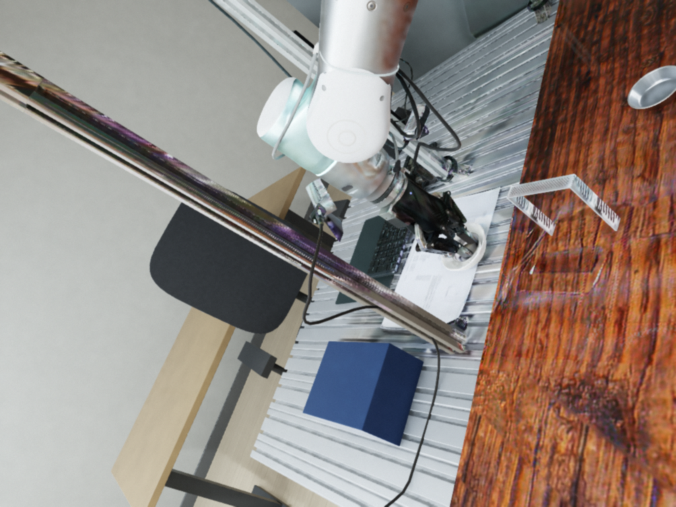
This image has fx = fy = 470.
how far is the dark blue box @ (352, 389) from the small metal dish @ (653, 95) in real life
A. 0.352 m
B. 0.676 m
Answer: B. 0.676 m
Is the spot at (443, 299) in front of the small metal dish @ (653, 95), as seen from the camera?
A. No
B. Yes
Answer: A. No
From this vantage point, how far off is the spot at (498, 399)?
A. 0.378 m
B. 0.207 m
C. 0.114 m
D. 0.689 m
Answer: D. 0.689 m
